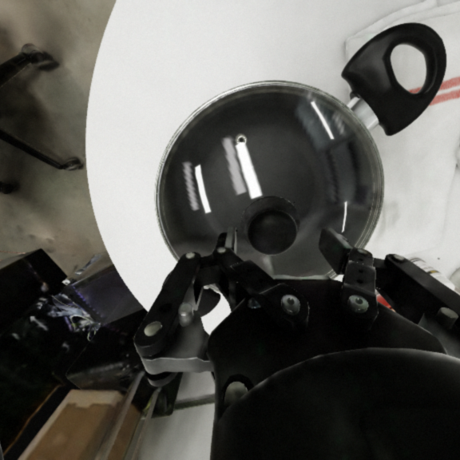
Measured from the camera, the black pot located at (394, 112) is 0.168 m away.
The distance separating pixel (107, 78) from the fingertips is 0.297 m.
Compared with the fingertips, the black pot located at (394, 112) sits off to the side by 0.105 m right.
Taken left-right from the claw, pixel (380, 65) is located 0.081 m right.
In this image, pixel (250, 212) sits on the gripper's left.
